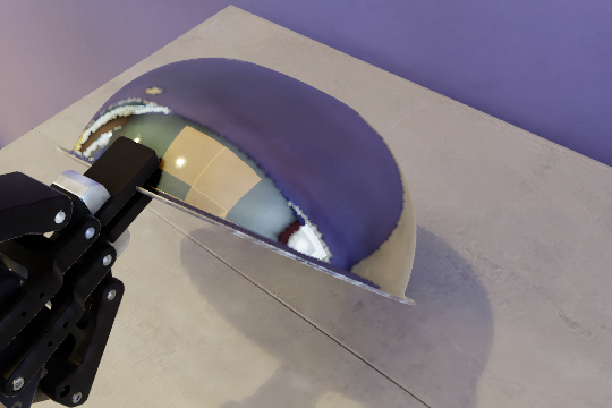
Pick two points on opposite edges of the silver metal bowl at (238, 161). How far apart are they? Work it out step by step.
True span ≈ 15.1 cm
Opposite edges: (117, 91), (415, 222)
Apparent span = sqrt((415 - 117)^2 + (222 - 91)^2) = 326 px
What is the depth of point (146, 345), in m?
0.442
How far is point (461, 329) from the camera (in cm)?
42.4
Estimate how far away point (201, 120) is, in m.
0.313
